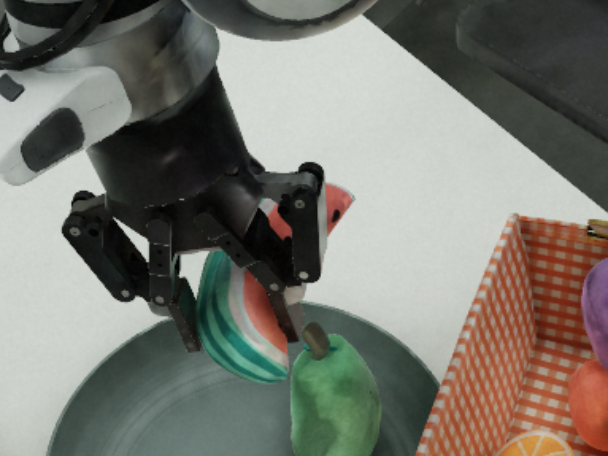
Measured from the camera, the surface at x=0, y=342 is 1131 mm away.
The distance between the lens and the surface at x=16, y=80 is 773 mm.
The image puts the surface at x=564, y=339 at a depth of 1073 mm.
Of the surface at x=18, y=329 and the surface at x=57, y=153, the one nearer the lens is the surface at x=57, y=153.
